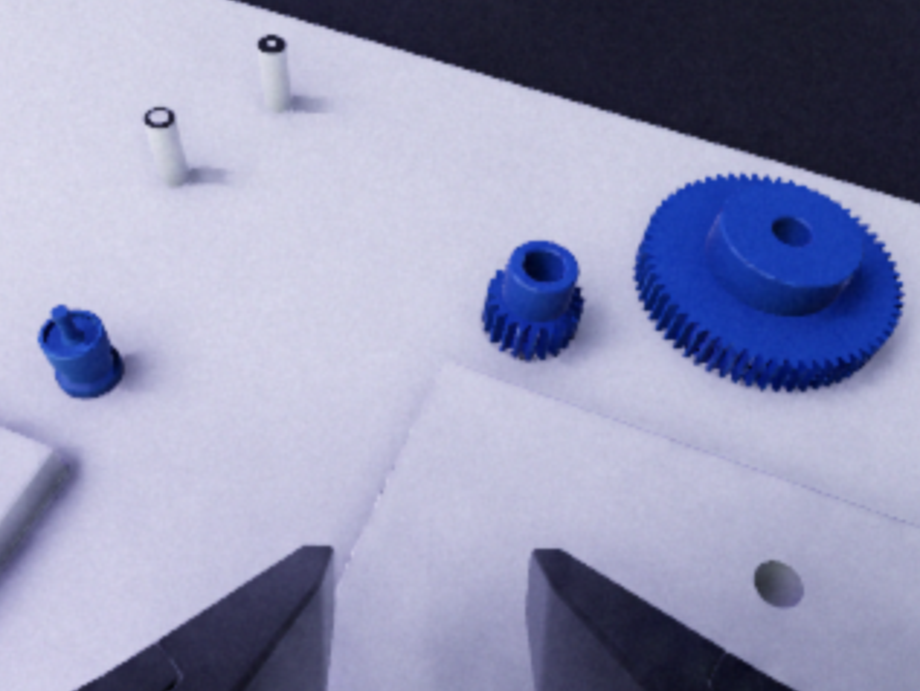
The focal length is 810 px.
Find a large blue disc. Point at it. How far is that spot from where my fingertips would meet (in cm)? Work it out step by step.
Where the fingertips would meet: at (431, 587), depth ≈ 10.8 cm
Large blue disc: at (727, 262), depth ≈ 18.5 cm
Forward = object depth − fingertip depth = 18.5 − 10.8 = 7.7 cm
Right of the fingertips ≈ 6.9 cm
Down from the fingertips ≈ -6.0 cm
Total distance = √(forward² + right² + down²) = √(7.7² + 6.9² + (-6.0)²) = 12.0 cm
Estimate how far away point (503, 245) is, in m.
0.21
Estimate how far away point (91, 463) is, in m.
0.17
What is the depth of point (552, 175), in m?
0.22
